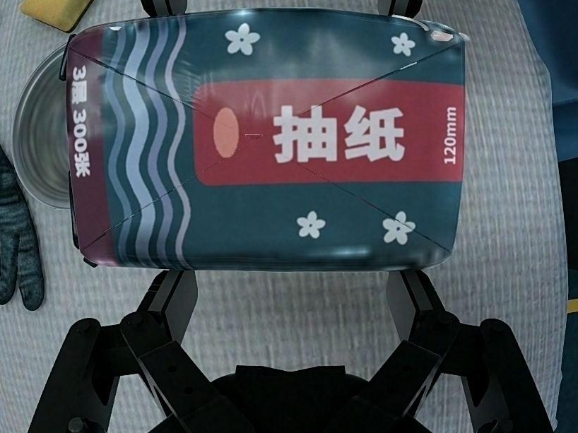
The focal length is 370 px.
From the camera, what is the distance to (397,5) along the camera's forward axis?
0.120m

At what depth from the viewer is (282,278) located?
0.258 meters

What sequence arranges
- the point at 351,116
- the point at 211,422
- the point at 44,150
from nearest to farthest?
the point at 211,422, the point at 351,116, the point at 44,150

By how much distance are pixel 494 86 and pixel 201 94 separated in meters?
0.254

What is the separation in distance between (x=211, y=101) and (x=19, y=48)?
0.319 m

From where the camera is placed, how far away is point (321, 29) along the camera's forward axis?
113 millimetres

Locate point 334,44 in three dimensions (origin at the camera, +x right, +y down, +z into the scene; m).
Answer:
(0.015, -0.059, 0.114)

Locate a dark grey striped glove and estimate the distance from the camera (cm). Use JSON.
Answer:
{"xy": [1, 188], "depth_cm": 25.6}

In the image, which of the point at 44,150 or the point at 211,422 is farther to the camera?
the point at 44,150

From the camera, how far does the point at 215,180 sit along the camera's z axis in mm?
124

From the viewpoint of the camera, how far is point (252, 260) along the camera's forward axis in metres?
0.133

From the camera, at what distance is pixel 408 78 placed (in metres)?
0.116

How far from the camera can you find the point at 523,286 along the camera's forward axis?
25.2cm

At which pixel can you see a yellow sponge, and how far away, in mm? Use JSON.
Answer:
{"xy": [52, 3], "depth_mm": 242}

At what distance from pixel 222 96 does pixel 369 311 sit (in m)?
0.194

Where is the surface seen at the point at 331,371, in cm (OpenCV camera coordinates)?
(1.2, 4.4, 9.6)

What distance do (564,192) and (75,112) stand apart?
1.654 ft

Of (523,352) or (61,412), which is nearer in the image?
(61,412)

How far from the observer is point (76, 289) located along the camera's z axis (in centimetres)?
26.2
